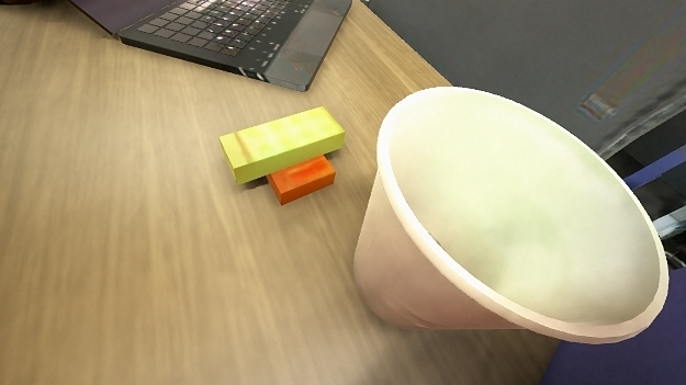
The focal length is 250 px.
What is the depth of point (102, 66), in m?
0.23
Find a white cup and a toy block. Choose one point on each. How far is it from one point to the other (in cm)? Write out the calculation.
White cup: pixel (520, 234), depth ≈ 12.7 cm
Toy block: pixel (296, 142), depth ≈ 17.5 cm
Gap across the image ≈ 13.3 cm
Depth gap = 17.5 - 12.7 = 4.8 cm
Distance = √(gap across the image² + depth gap²) = √(13.3² + 4.8²) = 14.1 cm
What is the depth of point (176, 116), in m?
0.21
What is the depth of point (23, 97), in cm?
19.7
